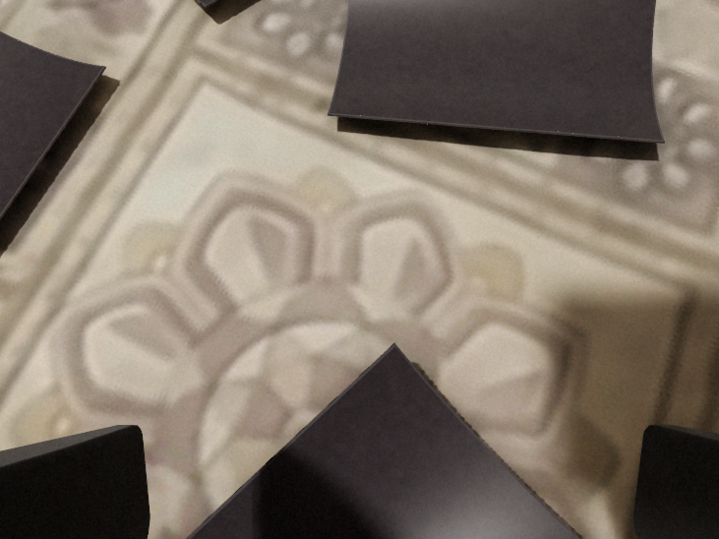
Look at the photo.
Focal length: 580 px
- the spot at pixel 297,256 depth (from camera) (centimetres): 14.1
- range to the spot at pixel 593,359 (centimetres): 13.0
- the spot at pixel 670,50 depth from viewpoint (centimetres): 15.5
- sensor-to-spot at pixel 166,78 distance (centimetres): 15.7
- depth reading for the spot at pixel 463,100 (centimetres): 14.9
